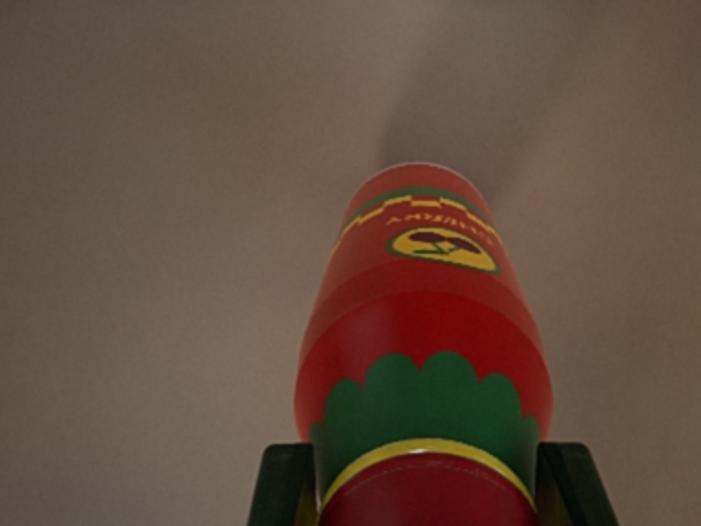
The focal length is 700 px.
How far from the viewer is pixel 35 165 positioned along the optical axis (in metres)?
0.305

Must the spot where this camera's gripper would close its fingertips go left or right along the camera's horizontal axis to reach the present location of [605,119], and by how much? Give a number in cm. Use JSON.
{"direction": "right", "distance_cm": 9.2}

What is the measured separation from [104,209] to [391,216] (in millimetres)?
166

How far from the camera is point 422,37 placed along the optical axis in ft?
0.910

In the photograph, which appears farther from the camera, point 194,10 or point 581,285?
point 581,285

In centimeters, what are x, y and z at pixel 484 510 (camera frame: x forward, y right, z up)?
(9.3, 1.8, -3.3)

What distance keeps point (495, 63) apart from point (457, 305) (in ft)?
0.563

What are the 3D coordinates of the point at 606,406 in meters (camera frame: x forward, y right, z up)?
(0.326, 0.122, -0.068)

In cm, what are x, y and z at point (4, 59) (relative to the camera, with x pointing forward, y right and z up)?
(29.1, -13.8, 8.2)

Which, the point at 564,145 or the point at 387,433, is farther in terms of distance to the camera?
the point at 564,145

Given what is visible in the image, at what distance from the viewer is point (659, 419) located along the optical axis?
32.6 cm

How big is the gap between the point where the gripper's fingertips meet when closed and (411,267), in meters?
0.048

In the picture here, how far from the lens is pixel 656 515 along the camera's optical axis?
1.128 feet

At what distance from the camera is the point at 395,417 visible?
11.5 cm

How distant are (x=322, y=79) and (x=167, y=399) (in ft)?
0.546

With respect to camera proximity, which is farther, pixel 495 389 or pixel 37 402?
pixel 37 402

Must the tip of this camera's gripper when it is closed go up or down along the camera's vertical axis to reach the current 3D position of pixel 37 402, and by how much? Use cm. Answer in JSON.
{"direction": "down", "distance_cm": 2.7}

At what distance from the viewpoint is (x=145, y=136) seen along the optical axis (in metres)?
0.298

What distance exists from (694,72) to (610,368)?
135 mm

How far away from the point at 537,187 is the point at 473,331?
177 millimetres

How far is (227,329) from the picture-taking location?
0.324 meters

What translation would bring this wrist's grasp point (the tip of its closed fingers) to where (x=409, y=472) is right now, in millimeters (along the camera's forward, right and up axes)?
(-22, -5, 10)

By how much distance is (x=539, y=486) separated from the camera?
0.115 m

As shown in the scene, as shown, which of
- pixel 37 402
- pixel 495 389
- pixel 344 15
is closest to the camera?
pixel 495 389

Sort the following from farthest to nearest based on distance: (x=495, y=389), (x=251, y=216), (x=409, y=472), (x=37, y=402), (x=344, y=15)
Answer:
1. (x=37, y=402)
2. (x=251, y=216)
3. (x=344, y=15)
4. (x=495, y=389)
5. (x=409, y=472)

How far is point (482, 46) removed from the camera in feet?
0.908

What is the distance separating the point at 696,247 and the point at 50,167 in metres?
0.280
